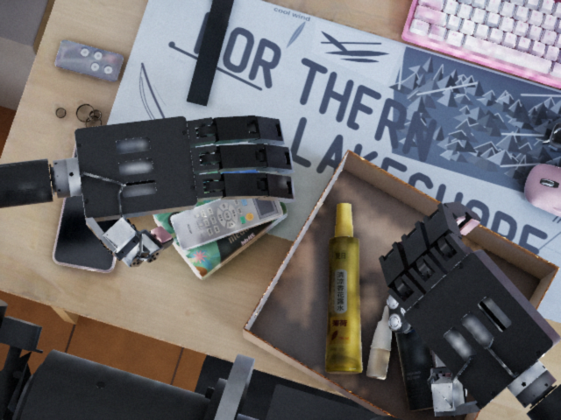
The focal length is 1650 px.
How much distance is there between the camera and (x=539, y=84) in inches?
85.06

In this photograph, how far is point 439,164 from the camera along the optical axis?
7.015 feet

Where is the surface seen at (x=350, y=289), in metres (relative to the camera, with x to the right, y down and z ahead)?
(0.087, 0.099, 2.064)

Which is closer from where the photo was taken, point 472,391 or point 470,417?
point 472,391

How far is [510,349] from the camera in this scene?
68.57 inches

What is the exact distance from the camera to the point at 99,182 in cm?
191.1

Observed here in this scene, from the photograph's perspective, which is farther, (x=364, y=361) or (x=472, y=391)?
(x=364, y=361)

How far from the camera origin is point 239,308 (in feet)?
6.897

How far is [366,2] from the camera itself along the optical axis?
7.150 feet

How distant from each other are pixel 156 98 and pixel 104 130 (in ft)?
0.776

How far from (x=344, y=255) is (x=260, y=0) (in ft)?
1.199

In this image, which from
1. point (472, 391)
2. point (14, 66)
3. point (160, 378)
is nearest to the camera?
point (472, 391)

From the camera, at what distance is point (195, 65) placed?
84.76 inches

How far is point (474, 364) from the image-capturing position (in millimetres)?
1757

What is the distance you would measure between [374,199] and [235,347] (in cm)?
26.2

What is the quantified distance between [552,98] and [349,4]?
11.56 inches

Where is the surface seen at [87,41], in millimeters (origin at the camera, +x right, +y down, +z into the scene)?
(-253, -221, 2162)
